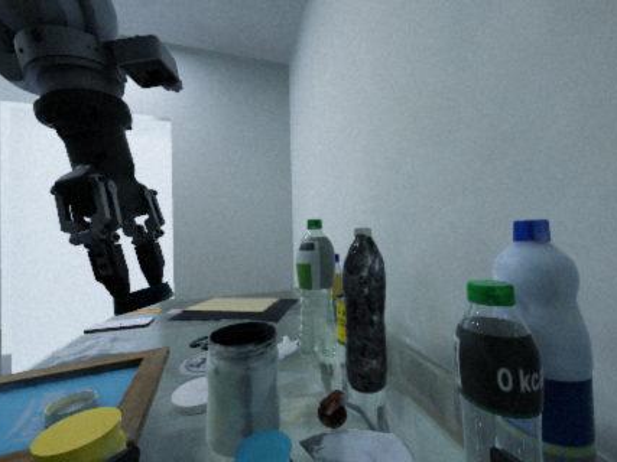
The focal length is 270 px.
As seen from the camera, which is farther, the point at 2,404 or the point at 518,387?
the point at 2,404

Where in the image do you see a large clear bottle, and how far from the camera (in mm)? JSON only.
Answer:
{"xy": [315, 334], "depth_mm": 532}

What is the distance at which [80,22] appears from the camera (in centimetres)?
25.8

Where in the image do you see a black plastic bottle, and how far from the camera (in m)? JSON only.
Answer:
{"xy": [359, 348], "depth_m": 0.421}

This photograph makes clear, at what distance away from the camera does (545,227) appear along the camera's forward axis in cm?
24.6

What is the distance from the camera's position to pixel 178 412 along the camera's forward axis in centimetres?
40.1

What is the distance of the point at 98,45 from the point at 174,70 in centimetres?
6.2

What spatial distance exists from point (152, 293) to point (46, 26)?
0.245 metres

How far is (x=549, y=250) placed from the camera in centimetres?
23.8

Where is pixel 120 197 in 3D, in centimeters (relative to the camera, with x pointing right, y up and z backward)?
(-17.8, 3.2, -26.4)

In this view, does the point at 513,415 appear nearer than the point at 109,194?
Yes

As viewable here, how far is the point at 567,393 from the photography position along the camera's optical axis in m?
0.219

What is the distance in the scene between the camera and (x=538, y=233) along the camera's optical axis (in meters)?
0.246

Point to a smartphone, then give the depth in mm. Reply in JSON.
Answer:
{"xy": [116, 324], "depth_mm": 836}

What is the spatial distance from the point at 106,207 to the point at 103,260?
45 millimetres

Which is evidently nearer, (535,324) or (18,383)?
(535,324)

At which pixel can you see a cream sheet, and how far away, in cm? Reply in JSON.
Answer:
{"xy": [240, 306], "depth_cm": 95.7}

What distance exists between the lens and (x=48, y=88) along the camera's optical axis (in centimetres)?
24.5

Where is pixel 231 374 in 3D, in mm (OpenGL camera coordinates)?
(-87, -166, -311)

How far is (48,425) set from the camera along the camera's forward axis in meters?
0.386
